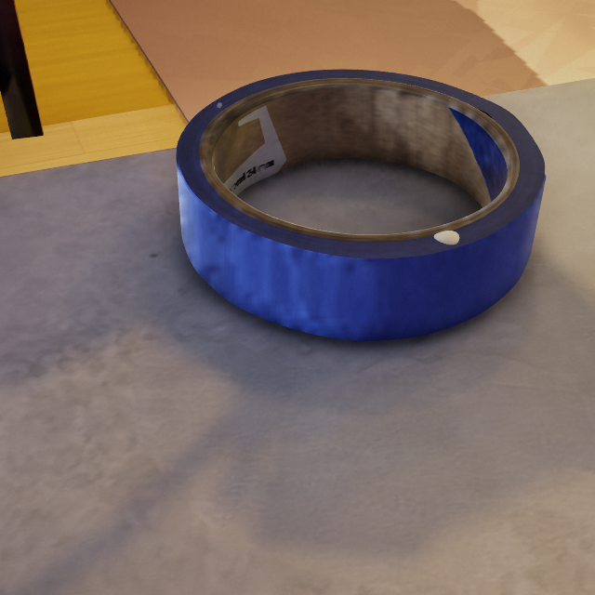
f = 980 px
The blue masking tape at column 356, row 288 lies at roughly nine inches from the camera.
The estimated depth of point column 157, row 190 from the camera is eleven inches.
In this image, the depth of point column 319, row 436 is roughly eight inches.
